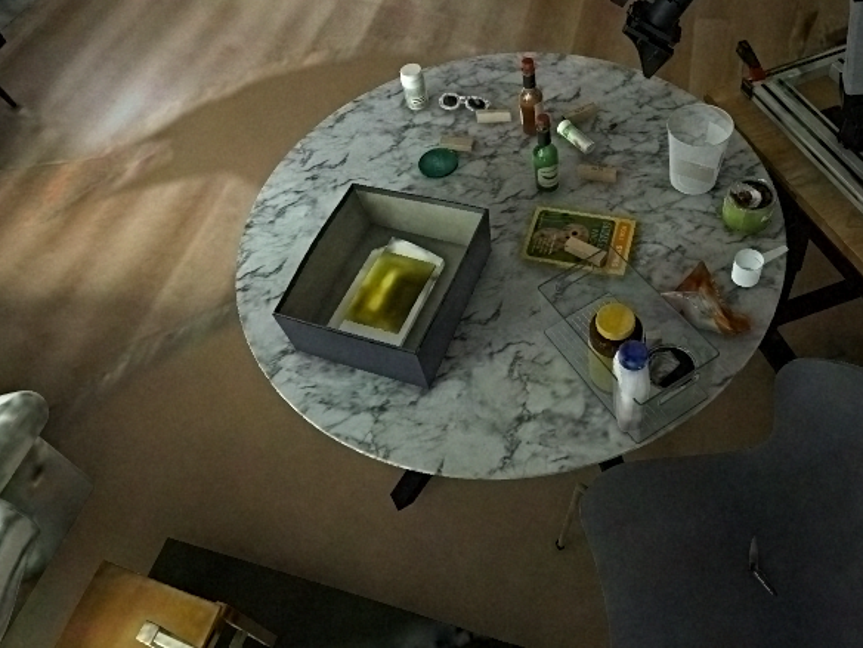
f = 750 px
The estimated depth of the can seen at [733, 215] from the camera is 1.33 metres.
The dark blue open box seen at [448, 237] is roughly 0.30 metres across.
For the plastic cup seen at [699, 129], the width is 0.10 metres.
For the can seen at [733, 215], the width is 0.08 metres.
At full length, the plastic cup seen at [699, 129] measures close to 0.16 metres.
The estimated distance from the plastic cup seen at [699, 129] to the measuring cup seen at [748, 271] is 0.31 metres.
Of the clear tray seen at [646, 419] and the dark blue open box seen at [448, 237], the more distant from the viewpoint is the dark blue open box.
